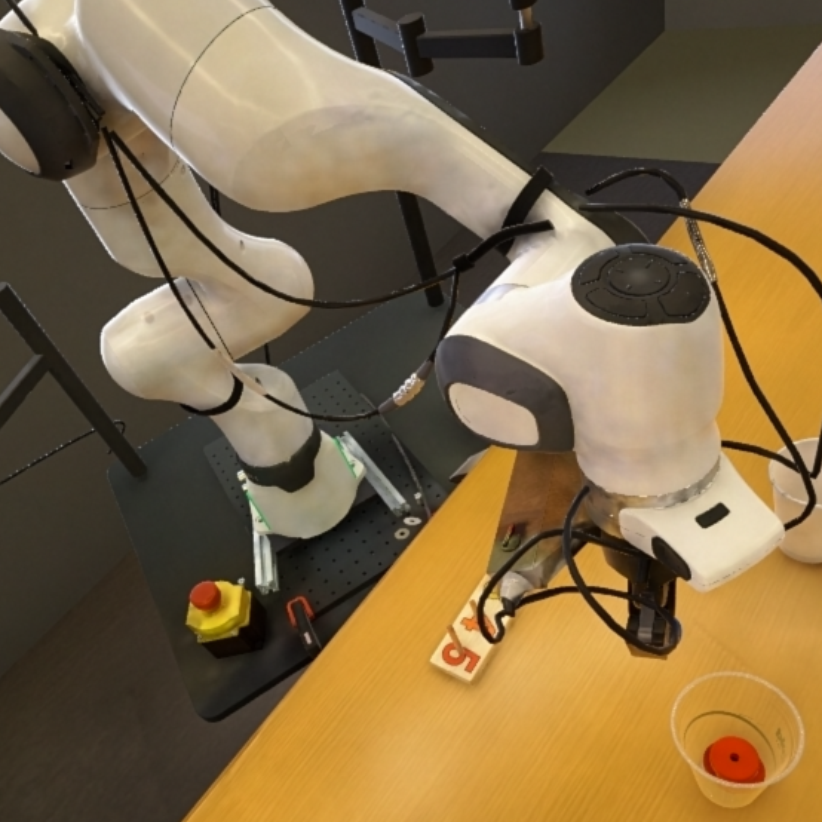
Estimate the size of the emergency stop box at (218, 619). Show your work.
True size ≈ 10.6 cm
Edges: (186, 617), (265, 622)
Size in the image = √((265 − 186)² + (622 − 617)²) = 79 px
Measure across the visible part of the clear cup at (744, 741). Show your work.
True size ≈ 9.4 cm
Edges: (707, 675), (768, 785)
Size in the image = √((768 − 707)² + (785 − 675)²) = 126 px
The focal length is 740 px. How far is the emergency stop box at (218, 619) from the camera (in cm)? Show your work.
Depth = focal length × true size / size in the image = 740 × 10.6 / 79 = 99.3 cm
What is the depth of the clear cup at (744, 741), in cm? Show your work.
Depth = focal length × true size / size in the image = 740 × 9.4 / 126 = 55.2 cm
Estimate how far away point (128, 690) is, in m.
2.20
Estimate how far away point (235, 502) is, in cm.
120.6
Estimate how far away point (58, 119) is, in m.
0.51
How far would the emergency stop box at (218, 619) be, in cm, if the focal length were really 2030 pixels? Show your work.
Depth = focal length × true size / size in the image = 2030 × 10.6 / 79 = 272.4 cm
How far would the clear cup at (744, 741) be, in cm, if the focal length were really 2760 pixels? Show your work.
Depth = focal length × true size / size in the image = 2760 × 9.4 / 126 = 205.9 cm
